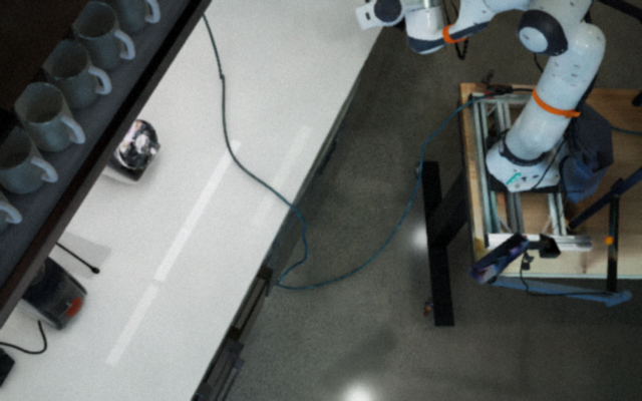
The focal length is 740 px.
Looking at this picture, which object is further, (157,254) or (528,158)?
(528,158)

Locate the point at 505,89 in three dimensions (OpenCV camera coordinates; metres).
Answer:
(0.572, -0.345, 2.299)

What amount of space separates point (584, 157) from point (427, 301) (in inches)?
37.69

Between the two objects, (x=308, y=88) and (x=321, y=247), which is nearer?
(x=308, y=88)

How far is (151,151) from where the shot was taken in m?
1.89

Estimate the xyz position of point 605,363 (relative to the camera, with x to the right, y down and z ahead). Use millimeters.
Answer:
(1084, 621, 2817)

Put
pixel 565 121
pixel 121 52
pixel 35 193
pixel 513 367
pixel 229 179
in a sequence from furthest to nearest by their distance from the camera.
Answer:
pixel 513 367 → pixel 229 179 → pixel 565 121 → pixel 121 52 → pixel 35 193

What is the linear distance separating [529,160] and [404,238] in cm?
94.2

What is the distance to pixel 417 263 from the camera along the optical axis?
289.2cm

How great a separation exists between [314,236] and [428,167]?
0.53 meters

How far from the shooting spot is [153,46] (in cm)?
139.2

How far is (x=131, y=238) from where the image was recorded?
6.332 ft

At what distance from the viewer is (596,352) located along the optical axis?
9.282 ft

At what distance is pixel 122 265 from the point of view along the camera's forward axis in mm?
1901

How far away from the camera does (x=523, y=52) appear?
3306 millimetres

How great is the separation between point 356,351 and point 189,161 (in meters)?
1.10

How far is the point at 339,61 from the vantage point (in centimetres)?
218.9

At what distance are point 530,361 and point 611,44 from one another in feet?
5.04

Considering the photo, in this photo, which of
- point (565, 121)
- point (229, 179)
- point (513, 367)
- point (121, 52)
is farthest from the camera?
point (513, 367)

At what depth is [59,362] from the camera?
1.80 meters

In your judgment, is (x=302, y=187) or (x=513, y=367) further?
(x=513, y=367)

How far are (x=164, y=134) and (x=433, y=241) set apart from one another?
45.06 inches

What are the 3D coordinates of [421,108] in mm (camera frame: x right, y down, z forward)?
(430, -391, 3150)
